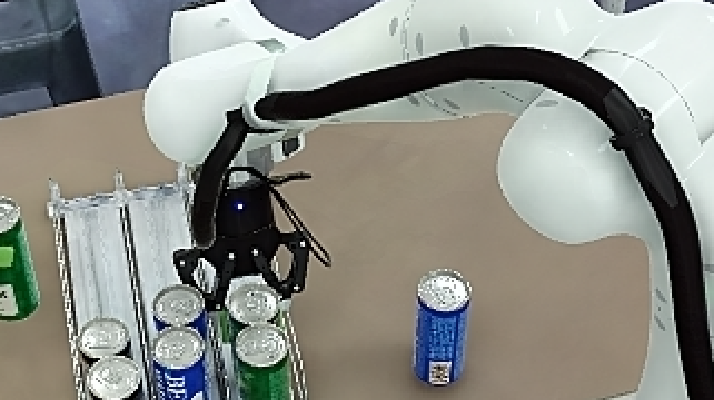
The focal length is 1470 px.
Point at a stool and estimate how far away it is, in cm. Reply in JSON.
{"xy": [43, 56], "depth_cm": 265.7}
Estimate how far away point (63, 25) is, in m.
2.643
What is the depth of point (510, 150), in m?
1.008
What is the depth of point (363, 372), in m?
1.553
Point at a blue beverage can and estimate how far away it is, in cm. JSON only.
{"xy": [185, 358], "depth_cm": 140.4}
